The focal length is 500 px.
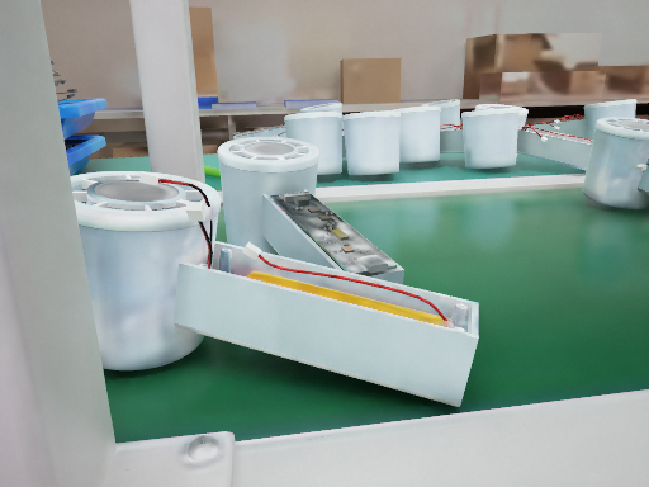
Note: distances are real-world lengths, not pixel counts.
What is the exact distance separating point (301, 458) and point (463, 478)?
0.135 feet

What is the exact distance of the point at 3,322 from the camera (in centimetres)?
8.1

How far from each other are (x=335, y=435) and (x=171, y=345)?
7.3cm

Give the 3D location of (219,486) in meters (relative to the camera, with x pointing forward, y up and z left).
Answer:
(0.119, -0.058, 0.025)

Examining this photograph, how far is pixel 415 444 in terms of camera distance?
135 mm

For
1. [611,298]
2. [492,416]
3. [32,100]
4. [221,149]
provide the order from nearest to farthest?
[32,100] → [492,416] → [611,298] → [221,149]

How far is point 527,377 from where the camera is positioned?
0.174 meters

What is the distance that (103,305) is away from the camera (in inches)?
6.48

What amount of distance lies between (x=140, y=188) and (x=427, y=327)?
0.112m

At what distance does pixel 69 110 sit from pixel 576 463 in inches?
18.18

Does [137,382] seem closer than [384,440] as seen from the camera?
No

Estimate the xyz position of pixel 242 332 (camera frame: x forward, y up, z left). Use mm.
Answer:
(169, -30, 28)

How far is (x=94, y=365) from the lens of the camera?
11.9 centimetres

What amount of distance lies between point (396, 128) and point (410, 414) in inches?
14.57

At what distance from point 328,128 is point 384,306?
0.341 m

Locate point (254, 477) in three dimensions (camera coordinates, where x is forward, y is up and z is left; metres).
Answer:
(0.125, -0.058, 0.018)

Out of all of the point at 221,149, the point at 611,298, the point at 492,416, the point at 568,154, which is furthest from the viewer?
the point at 568,154

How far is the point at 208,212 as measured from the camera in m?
0.172

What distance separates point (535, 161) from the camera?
591 millimetres

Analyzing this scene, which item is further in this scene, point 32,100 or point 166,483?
point 166,483

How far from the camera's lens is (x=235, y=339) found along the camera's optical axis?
0.171m

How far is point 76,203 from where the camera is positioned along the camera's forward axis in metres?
0.157

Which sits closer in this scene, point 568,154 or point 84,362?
point 84,362
